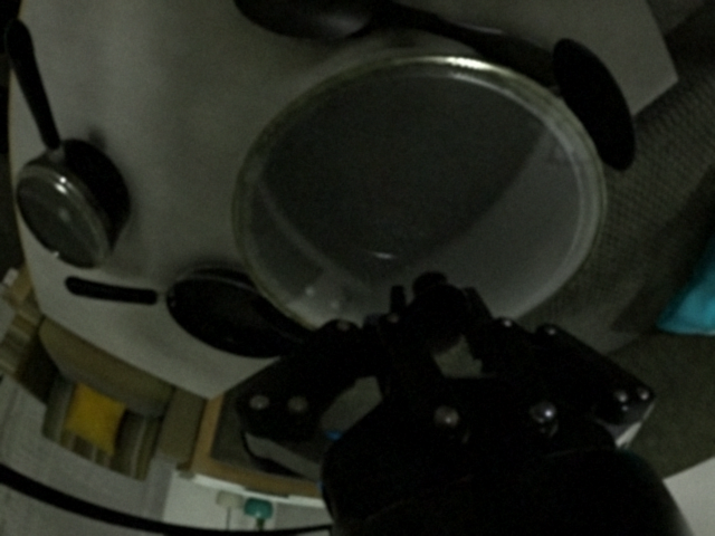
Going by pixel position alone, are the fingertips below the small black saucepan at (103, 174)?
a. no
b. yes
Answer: b
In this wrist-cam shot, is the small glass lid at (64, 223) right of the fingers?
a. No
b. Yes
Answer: a
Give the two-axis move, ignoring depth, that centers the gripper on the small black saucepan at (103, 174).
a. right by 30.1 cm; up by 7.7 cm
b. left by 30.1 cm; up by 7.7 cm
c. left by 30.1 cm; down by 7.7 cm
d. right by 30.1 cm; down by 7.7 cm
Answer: b
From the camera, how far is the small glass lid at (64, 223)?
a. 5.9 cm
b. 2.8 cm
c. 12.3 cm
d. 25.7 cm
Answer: d
